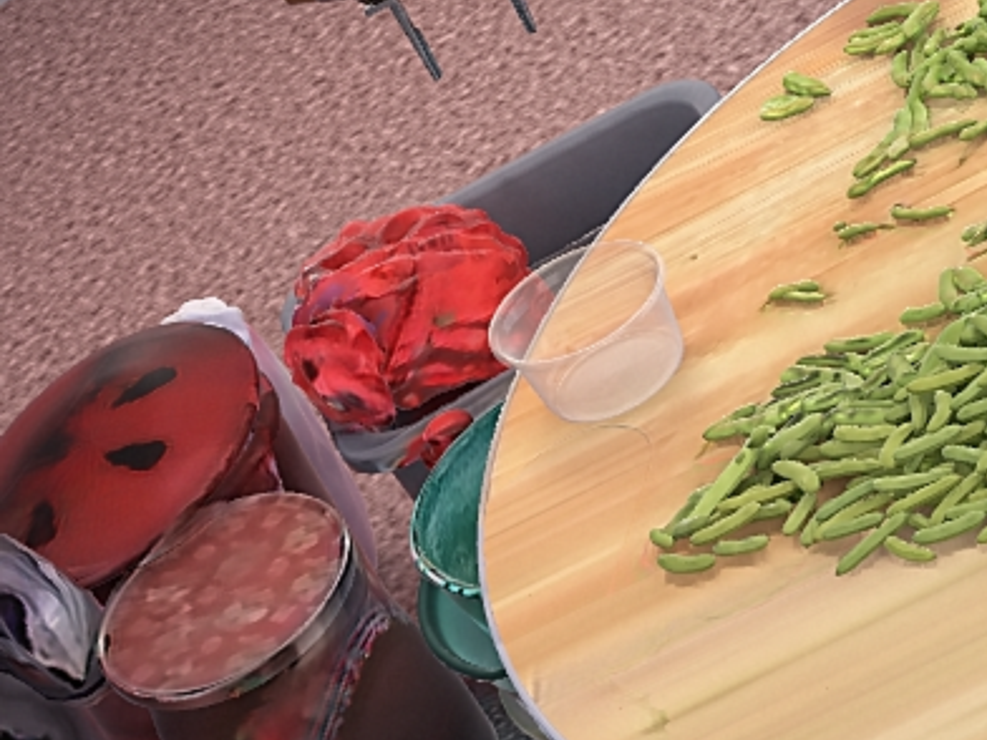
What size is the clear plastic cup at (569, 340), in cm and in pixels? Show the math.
Physical span: about 12.4 cm
Opposite edges: (503, 363), (672, 307)
Span in the image = sqrt((672 - 503)^2 + (363 - 307)^2) = 178 px
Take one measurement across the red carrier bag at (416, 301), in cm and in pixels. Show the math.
Physical span: about 24.0 cm
Opposite edges: (284, 363), (525, 251)
Span in the image = sqrt((525 - 284)^2 + (363 - 251)^2) = 266 px
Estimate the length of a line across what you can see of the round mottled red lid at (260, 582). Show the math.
Physical span: about 24.9 cm
Opposite edges: (110, 685), (347, 523)
Span in the image = sqrt((347 - 110)^2 + (685 - 523)^2) = 287 px
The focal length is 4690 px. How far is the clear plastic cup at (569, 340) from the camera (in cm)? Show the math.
Depth = focal length * physical span / span in the image = 4690 * 12.4 / 178 = 326.7 cm
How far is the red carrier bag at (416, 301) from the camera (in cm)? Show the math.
Depth = focal length * physical span / span in the image = 4690 * 24.0 / 266 = 423.2 cm
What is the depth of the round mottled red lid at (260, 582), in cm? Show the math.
Depth = focal length * physical span / span in the image = 4690 * 24.9 / 287 = 406.9 cm
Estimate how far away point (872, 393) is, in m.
3.15
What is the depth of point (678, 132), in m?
4.53
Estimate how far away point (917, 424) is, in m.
3.07
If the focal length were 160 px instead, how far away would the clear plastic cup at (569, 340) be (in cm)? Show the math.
Depth = focal length * physical span / span in the image = 160 * 12.4 / 178 = 11.1 cm
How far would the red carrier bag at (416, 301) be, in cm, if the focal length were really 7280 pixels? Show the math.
Depth = focal length * physical span / span in the image = 7280 * 24.0 / 266 = 656.8 cm
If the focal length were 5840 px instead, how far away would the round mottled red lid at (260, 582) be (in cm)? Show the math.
Depth = focal length * physical span / span in the image = 5840 * 24.9 / 287 = 506.7 cm
